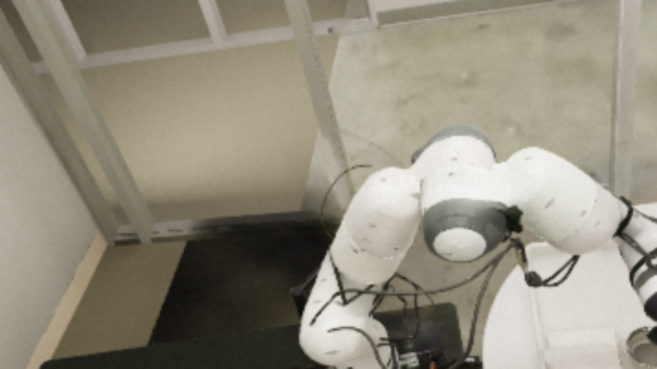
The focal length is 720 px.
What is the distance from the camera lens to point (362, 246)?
106.0 cm

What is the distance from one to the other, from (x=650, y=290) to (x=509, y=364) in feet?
1.587

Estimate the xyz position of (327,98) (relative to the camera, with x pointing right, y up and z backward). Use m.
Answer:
(-0.003, 0.317, -2.649)

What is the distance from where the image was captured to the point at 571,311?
157.1 centimetres

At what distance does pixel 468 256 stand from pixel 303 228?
2.134 metres

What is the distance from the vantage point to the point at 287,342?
5.490 feet

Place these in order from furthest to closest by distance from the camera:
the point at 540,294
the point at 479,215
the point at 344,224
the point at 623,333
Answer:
1. the point at 540,294
2. the point at 623,333
3. the point at 344,224
4. the point at 479,215

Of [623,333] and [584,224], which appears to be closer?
[584,224]

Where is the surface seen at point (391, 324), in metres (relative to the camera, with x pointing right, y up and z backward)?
(0.145, -0.320, -1.646)

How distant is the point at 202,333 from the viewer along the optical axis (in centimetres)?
276.2

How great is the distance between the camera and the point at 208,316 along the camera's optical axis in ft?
9.259

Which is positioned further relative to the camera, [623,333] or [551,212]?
[623,333]

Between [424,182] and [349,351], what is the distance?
318 millimetres

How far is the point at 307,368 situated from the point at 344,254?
584 mm

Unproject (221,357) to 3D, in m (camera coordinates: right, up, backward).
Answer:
(-0.250, -0.403, -1.684)

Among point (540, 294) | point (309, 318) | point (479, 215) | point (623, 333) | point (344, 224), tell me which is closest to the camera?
point (479, 215)

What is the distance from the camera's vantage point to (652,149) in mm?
2994

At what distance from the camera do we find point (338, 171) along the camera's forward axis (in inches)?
111.44

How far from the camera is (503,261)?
2704 millimetres

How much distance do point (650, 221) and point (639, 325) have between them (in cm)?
44.0

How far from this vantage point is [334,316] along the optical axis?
1146 millimetres

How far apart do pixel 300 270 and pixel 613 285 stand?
151.3 cm
